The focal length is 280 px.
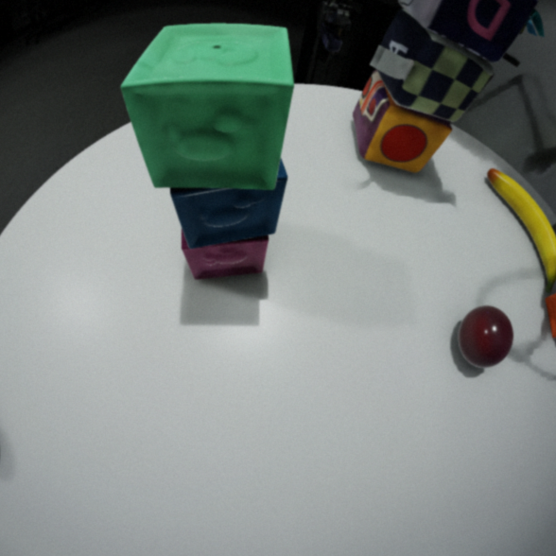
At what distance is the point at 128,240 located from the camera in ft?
0.714

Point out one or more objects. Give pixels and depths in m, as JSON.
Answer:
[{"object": "dark red plum", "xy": [491, 343], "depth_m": 0.176}, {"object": "blue building block", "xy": [252, 215], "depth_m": 0.153}, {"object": "yellow banana", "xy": [525, 202], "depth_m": 0.270}, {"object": "toy cube block", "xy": [391, 130], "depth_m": 0.232}, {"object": "green building block", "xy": [202, 98], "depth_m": 0.077}]

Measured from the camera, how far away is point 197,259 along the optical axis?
0.611ft

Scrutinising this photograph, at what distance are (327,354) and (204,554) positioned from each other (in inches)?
7.45

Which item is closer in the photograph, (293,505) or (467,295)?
(293,505)

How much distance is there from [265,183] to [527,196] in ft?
1.250

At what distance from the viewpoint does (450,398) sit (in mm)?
200

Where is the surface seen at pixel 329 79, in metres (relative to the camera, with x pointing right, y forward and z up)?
(0.338, 1.554, 1.317)

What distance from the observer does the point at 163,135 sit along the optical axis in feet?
0.295

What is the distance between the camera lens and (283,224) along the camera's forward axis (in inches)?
9.41

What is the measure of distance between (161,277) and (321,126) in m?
0.239

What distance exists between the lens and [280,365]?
0.198 meters

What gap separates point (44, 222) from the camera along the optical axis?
21.3 cm

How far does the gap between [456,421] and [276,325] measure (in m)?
0.181

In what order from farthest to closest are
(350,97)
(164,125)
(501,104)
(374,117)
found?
(501,104)
(350,97)
(374,117)
(164,125)

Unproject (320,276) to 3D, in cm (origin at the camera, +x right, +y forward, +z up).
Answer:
(3.4, 22.6, 0.1)

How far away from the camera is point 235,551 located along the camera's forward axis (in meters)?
0.140

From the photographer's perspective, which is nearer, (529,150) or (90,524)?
(90,524)
